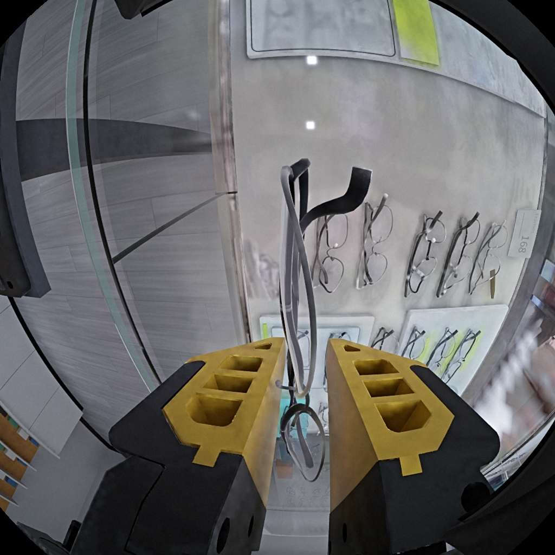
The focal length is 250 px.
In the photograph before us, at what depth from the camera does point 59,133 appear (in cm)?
12.0

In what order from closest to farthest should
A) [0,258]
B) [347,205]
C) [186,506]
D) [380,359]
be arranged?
[186,506] < [347,205] < [380,359] < [0,258]

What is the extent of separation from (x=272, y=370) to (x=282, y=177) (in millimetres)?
48

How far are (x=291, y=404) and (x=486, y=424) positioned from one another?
0.287 feet

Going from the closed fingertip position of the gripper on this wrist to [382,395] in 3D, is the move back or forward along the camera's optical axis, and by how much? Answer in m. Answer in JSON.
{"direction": "back", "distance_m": 0.035}

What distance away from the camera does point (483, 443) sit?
0.085 feet

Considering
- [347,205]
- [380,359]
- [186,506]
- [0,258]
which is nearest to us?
[186,506]

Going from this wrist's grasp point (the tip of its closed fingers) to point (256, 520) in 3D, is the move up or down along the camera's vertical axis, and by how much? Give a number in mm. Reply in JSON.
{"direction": "down", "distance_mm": 35}

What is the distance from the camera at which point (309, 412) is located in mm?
78

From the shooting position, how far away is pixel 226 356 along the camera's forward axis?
71 mm

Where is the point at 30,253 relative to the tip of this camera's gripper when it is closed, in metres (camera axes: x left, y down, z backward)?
(0.170, -0.043, -0.010)

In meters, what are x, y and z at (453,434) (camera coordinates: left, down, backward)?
(-0.032, 0.028, -0.030)

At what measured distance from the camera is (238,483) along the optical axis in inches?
1.13

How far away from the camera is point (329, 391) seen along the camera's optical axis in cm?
8.3

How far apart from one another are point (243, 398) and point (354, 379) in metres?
0.03

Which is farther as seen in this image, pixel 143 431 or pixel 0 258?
pixel 0 258

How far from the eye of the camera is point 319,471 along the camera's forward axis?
66mm

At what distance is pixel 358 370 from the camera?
0.07 m

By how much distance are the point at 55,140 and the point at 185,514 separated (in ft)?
0.78

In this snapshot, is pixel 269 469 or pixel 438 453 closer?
pixel 438 453

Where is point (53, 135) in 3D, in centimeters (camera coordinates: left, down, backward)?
(17.7, -11.2, -11.5)

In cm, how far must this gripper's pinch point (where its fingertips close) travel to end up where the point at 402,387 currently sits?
4.5

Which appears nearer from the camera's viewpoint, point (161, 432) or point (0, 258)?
point (161, 432)

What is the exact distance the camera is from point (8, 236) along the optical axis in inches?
3.39

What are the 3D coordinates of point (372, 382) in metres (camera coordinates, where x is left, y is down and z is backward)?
(-0.024, 0.026, -0.055)

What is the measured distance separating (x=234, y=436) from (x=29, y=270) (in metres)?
0.17

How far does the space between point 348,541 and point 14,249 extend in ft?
0.67
